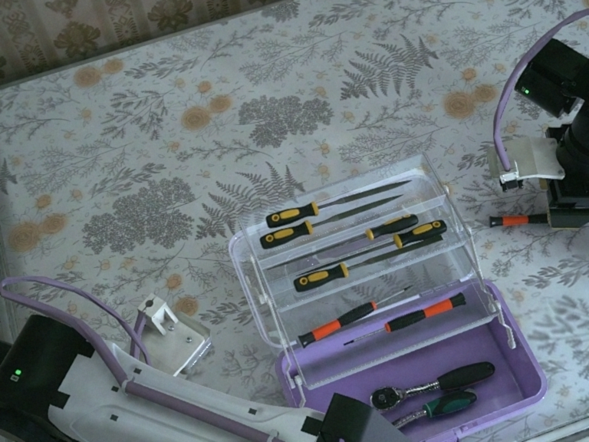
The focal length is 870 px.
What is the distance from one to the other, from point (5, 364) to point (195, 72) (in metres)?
0.726

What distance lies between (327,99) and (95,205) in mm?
350

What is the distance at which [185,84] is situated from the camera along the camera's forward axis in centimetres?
124.3

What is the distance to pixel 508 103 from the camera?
1.197m

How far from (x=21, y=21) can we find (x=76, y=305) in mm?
414

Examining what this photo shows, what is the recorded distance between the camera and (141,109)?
1.226 m

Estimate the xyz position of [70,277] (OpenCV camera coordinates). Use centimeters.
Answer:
(-28.4, 7.1, 110.3)

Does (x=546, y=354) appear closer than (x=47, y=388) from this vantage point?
No

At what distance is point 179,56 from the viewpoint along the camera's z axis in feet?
4.164

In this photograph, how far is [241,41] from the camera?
1.277 meters

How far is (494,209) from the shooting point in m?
1.118

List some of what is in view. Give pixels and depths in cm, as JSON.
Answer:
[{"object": "orange black screwdriver", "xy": [398, 321], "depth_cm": 95.6}, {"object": "long yellow black file", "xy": [299, 212], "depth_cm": 99.0}, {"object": "ratchet wrench", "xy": [462, 395], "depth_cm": 97.9}]

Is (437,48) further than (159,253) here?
Yes

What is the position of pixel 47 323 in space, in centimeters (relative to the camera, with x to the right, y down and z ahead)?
(-17.2, 7.1, 60.8)

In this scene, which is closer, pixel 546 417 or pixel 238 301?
pixel 546 417

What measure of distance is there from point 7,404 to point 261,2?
88.5 cm

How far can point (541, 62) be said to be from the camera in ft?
2.946

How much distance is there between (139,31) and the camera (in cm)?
129.4
